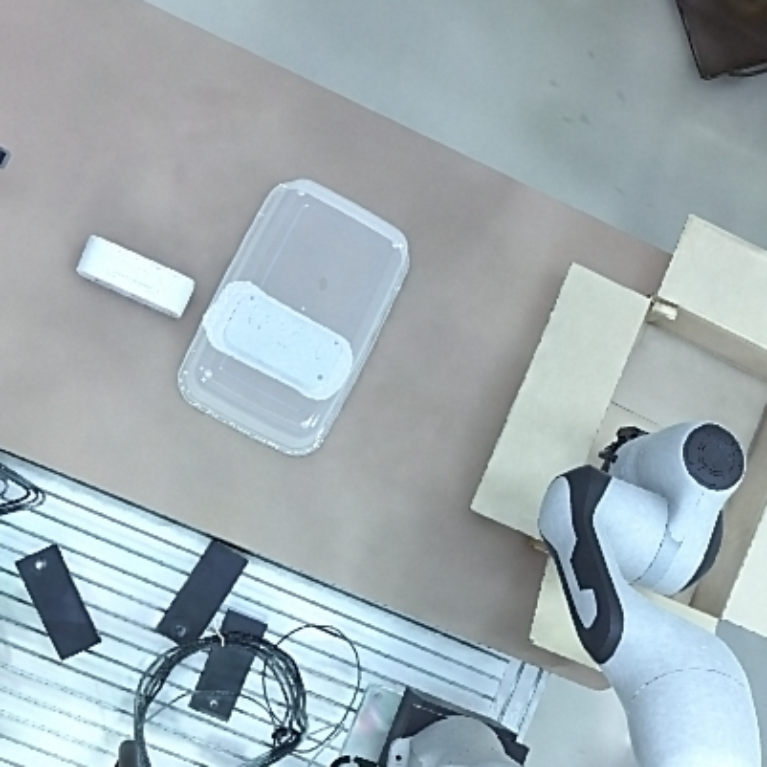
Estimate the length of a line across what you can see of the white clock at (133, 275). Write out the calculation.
True size ≈ 13.8 cm
Edge pixels: (82, 252), (187, 300)
Apparent size = √((187 − 82)² + (300 − 252)²) = 115 px
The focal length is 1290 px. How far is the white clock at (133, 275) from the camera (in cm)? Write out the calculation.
Depth = focal length × true size / apparent size = 1290 × 13.8 / 115 = 154.8 cm
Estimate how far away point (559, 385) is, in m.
1.629
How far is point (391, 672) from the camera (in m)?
1.870
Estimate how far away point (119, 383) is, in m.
1.647
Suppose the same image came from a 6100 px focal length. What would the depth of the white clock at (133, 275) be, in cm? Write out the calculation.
Depth = focal length × true size / apparent size = 6100 × 13.8 / 115 = 732.0 cm
